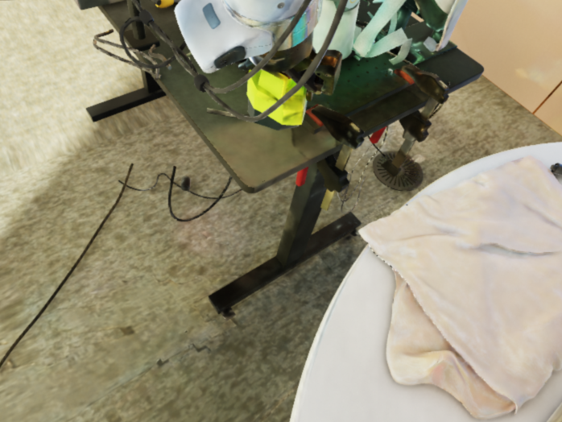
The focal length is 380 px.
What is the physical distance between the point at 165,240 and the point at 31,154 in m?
0.67

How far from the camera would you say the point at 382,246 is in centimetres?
58.8

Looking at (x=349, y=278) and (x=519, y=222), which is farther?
(x=519, y=222)

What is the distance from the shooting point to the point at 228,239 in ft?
4.50

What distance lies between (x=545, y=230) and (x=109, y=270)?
1.17 meters

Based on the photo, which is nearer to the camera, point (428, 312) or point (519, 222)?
point (428, 312)

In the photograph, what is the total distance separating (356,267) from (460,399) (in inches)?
8.13

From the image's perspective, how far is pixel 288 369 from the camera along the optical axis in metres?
1.15

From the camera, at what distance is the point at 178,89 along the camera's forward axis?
698 mm

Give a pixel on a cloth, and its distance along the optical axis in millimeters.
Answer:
[466, 316], 539 millimeters

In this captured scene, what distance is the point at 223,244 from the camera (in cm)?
135.6

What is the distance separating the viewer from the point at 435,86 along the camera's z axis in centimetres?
73.4

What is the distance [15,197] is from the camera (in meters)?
1.34

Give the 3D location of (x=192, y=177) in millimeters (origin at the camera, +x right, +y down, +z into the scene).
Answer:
(-353, -128, 1502)

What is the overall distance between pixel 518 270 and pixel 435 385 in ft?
0.79

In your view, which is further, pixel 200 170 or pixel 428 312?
pixel 200 170

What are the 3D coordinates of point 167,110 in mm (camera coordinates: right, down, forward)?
(-501, -437, 1687)

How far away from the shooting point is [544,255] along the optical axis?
2.043 ft
